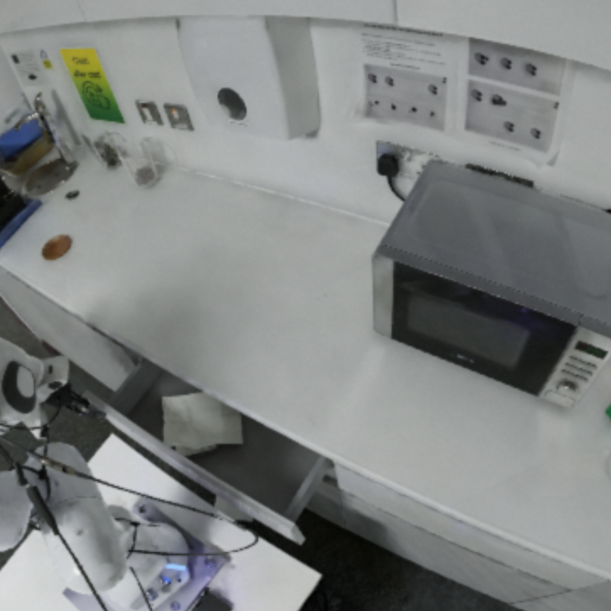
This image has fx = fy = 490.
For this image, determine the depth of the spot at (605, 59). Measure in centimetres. 39.5
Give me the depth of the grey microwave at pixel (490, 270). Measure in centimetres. 75.0
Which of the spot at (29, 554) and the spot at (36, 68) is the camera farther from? spot at (36, 68)
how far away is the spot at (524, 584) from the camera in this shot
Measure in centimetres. 97.1
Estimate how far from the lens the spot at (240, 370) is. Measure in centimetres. 99.7
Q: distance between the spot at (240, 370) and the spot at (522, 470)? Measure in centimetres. 59.1
